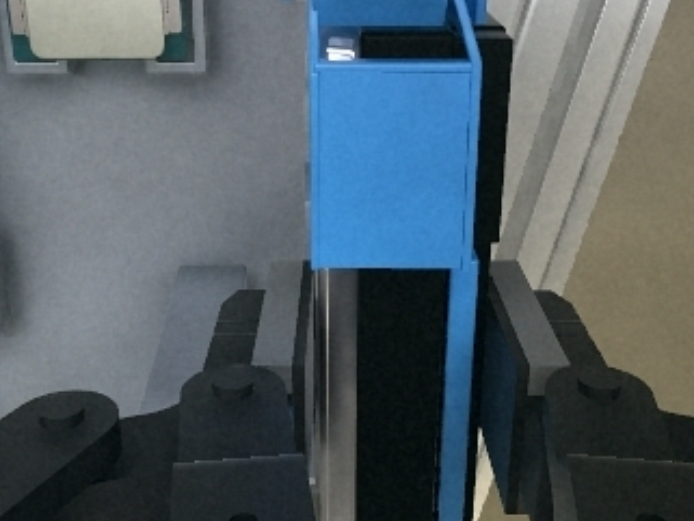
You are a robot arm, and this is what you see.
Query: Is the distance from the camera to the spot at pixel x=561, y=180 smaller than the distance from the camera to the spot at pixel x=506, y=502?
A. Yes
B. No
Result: B
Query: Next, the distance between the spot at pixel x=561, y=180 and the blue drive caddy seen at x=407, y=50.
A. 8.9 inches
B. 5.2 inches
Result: A
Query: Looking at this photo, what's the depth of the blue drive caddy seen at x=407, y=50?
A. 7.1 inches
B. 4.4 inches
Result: B
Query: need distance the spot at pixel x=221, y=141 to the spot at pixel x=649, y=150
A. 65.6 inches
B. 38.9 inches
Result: B
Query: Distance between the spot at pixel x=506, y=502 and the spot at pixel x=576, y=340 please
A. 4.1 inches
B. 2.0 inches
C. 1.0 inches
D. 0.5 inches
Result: C
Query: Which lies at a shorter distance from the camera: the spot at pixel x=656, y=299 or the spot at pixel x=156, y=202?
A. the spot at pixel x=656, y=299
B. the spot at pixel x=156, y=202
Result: B
